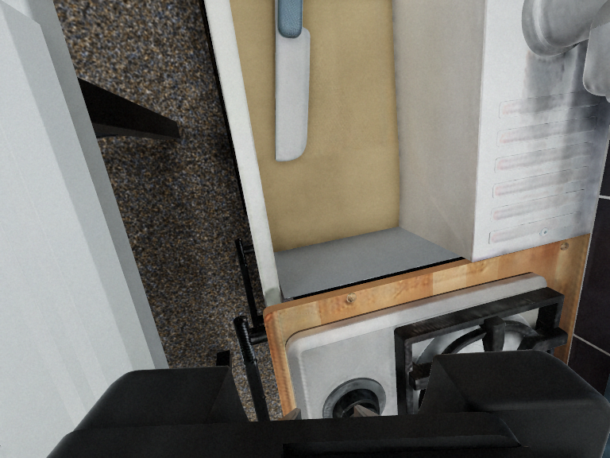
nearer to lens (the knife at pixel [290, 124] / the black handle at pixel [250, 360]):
knife
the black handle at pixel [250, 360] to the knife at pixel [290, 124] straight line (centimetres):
23.5
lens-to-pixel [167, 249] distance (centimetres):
67.6
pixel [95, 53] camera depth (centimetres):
54.8
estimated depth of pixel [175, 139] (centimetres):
61.9
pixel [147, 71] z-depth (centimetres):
57.4
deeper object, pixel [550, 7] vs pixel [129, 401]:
pixel [550, 7]
